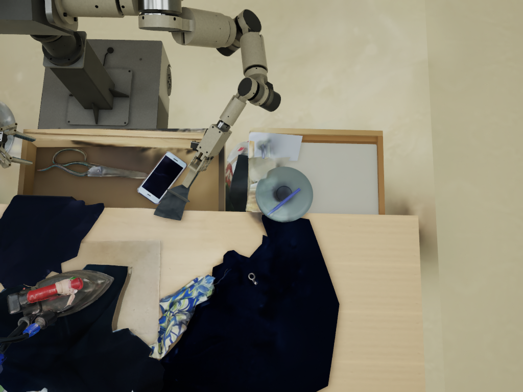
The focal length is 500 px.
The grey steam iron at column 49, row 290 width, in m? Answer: 0.12 m
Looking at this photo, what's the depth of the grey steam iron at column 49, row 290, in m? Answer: 1.29 m
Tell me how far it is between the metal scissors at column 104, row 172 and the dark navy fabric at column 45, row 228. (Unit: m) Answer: 0.25 m
